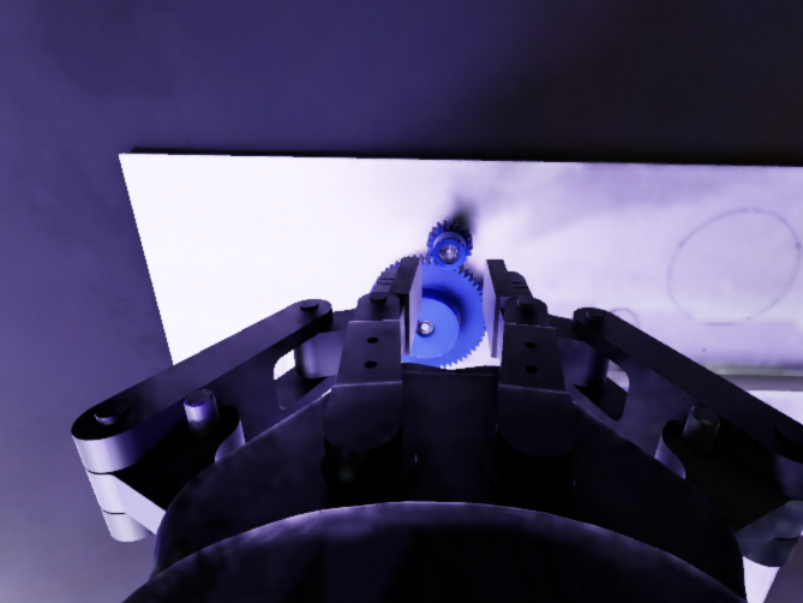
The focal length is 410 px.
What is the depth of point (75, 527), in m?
0.287
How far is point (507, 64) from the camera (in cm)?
17.9
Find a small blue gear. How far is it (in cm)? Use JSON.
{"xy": [456, 236], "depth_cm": 18.3}
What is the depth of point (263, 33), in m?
0.176
